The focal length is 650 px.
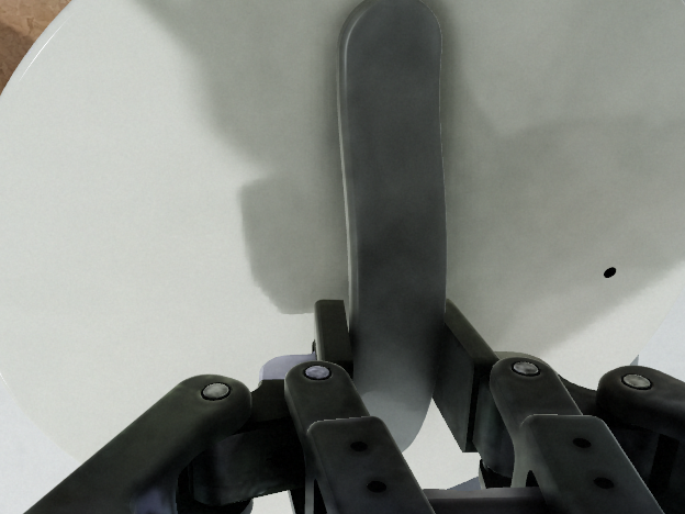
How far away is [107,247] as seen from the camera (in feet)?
0.499

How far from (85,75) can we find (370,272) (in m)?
0.072

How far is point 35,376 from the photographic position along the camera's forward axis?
0.169m

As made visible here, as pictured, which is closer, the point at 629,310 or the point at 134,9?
the point at 134,9

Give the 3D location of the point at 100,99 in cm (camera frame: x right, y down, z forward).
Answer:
(-5.1, -3.3, 13.3)

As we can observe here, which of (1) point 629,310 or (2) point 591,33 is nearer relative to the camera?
(2) point 591,33

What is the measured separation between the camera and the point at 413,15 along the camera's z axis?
13.5 cm

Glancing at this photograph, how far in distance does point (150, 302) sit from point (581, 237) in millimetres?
117

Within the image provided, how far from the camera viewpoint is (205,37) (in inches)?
5.17

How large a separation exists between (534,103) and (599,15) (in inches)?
0.86

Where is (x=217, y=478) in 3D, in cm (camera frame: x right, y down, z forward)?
(-2.2, 4.0, 11.4)

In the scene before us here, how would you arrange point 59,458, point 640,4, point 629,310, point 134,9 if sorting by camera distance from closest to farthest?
point 134,9, point 640,4, point 629,310, point 59,458

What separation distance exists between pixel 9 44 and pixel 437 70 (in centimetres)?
17.0

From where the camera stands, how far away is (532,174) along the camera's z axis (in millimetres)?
168

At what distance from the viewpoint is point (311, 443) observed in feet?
0.318

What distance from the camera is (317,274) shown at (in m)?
0.170

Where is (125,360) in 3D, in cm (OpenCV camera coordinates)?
(-5.9, 2.8, 17.2)

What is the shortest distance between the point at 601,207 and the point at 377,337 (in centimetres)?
7.5

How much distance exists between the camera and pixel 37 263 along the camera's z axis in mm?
150

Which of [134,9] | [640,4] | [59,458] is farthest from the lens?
[59,458]

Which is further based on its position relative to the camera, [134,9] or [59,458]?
[59,458]

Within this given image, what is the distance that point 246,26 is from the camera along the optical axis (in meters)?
0.132

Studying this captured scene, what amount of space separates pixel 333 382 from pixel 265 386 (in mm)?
17
